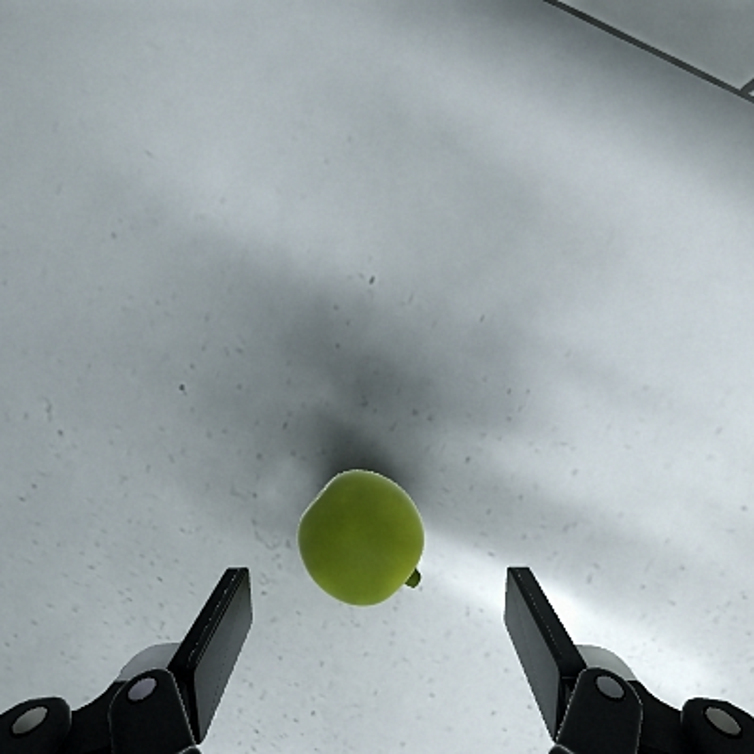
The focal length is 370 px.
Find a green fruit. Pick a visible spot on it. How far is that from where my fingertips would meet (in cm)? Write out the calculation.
Where the fingertips would meet: at (378, 566), depth ~ 13.8 cm
Green fruit: at (362, 532), depth ~ 15.9 cm
Forward = object depth - fingertip depth = 15.9 - 13.8 = 2.1 cm
Right of the fingertips ~ -0.7 cm
Down from the fingertips ~ -0.4 cm
Distance = sqrt(forward**2 + right**2 + down**2) = sqrt(2.1**2 + (-0.7)**2 + (-0.4)**2) = 2.2 cm
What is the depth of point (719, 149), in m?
0.204
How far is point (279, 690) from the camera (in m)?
0.212
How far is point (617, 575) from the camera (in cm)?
20.9
